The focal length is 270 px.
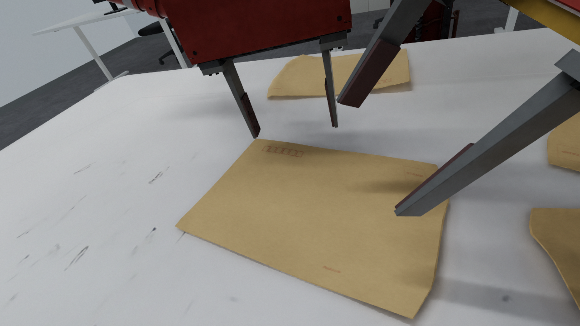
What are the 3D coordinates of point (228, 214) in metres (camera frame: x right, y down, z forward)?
(-0.065, 0.054, 0.289)

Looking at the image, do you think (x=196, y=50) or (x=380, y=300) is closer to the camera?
(x=380, y=300)

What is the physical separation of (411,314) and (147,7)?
0.465 metres

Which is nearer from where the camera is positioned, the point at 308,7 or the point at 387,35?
the point at 387,35

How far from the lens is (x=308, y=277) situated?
0.218 meters

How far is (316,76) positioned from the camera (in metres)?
0.495

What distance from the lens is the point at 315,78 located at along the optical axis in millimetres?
491

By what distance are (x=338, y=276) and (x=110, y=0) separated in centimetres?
46.4

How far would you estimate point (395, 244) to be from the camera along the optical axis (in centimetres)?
21.7

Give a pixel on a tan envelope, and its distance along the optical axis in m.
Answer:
(317, 190), 0.287 m

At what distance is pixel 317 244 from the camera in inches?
9.42

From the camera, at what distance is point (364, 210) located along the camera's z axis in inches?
10.00

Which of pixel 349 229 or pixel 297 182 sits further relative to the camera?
pixel 297 182

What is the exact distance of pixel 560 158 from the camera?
24.8 centimetres

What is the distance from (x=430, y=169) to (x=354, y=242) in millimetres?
114

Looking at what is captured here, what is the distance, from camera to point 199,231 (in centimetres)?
27.9

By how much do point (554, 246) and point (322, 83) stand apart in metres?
0.364

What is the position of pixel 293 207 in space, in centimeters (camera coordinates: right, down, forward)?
(0.3, 4.5, 27.7)
